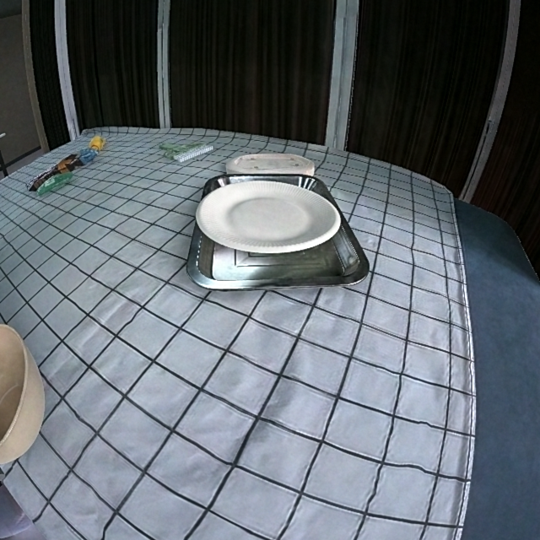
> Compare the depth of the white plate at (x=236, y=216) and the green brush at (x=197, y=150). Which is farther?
The green brush.
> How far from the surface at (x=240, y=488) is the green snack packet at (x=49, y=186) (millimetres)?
About 621 millimetres.
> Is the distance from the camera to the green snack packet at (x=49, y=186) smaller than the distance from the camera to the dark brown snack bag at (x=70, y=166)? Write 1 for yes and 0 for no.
1
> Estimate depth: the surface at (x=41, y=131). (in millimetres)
About 1021 millimetres.
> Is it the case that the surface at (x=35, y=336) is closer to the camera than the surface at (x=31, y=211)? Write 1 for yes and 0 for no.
1
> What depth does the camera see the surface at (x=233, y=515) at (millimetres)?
About 116 millimetres.
